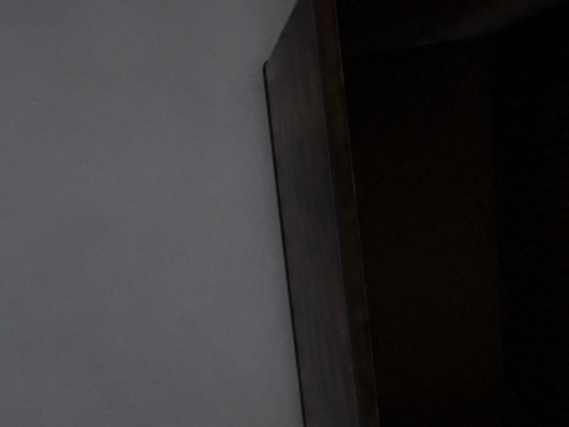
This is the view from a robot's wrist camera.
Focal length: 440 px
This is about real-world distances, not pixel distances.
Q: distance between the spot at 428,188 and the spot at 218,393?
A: ~18.3 cm.
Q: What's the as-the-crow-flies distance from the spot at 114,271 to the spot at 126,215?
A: ~3.5 cm.
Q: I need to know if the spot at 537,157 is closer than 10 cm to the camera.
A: Nope.
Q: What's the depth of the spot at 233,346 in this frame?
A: ~27.6 cm.
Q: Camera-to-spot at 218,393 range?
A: ~27.9 cm.
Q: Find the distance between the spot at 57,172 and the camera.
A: ~25.3 cm.
